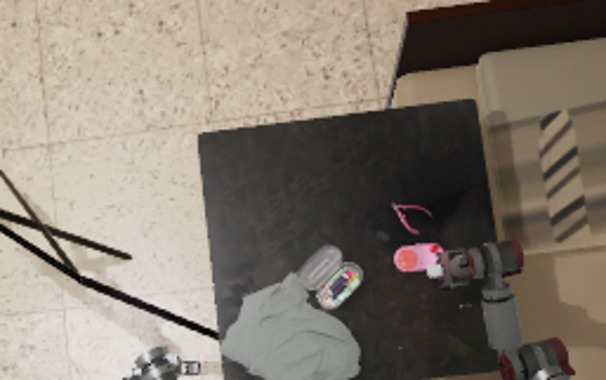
Input: camera to point 425,29 distance pls
A) 6.3 m
B) 2.9 m
Output: B
Input: From where this photo was taken, how far away is the clear plastic box located at 331,260?
A) 7.5 m
B) 12.4 m
C) 2.7 m
D) 4.5 m
Output: C
Input: Checking: how far is point 291,338 from my camera right now?
A) 1.3 m
B) 1.9 m
C) 2.7 m
D) 3.9 m
Output: C
Input: the striped pillow located at 552,107 or point 552,376 nearer to camera
A) point 552,376
B) the striped pillow located at 552,107
Output: A
Input: Camera-to-grey fabric garment located at 269,319 range?
A) 5.9 m
B) 2.7 m
Output: B
